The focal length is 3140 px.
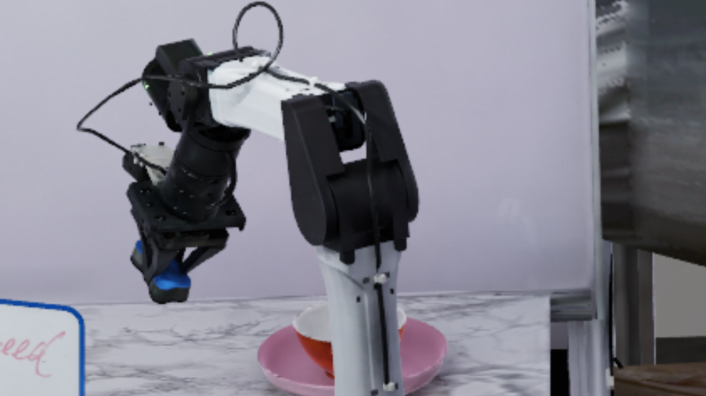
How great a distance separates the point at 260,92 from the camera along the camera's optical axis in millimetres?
2749

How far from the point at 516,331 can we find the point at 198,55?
0.614 metres

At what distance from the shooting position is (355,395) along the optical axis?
2.706 meters

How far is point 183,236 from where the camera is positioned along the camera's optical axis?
2.953m

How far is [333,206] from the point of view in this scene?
8.638 feet

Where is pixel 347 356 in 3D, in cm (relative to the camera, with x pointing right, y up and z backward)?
(-0.5, -13.7, -270.3)

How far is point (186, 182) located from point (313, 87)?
10.55 inches

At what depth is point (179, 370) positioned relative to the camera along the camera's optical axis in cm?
332.7

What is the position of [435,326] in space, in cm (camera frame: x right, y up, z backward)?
(9.0, -14.0, -340.6)

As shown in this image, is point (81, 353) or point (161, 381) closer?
point (81, 353)

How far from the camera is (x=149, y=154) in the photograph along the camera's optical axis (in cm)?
301.1

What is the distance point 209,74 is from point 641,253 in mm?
594

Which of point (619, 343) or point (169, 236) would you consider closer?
point (619, 343)

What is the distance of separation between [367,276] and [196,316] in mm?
820

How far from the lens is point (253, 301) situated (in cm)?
350.1

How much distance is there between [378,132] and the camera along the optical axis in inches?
104.91

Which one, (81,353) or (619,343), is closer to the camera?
(619,343)
